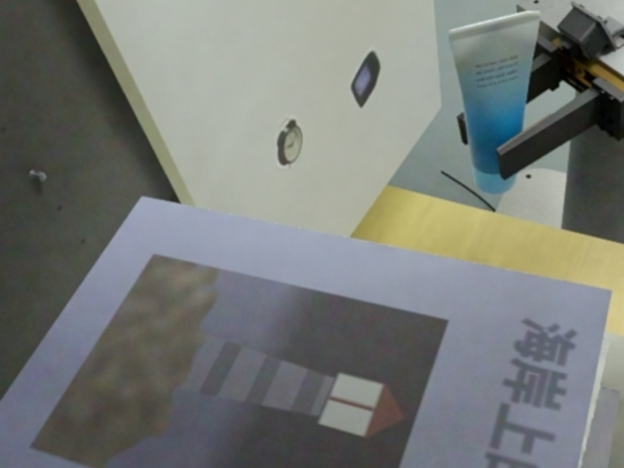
The vector from the blue white cream tube seen at (493, 76) to the lavender book seen at (193, 369) has a length of 0.24 meters.
The difference in camera distance, the blue white cream tube seen at (493, 76) minus the lavender book seen at (193, 369), is 0.10 meters.
The nearer to the camera, of pixel (334, 37) and pixel (611, 357), is pixel (611, 357).
Going straight from pixel (331, 197) to pixel (611, 357) covers 0.35 meters.
Of pixel (158, 372) and pixel (247, 207), the camera is closer to pixel (158, 372).
From where the picture was taken, pixel (39, 79) is about 0.42 meters away.
From the viewpoint of this photo, pixel (49, 373) is 0.35 meters away.
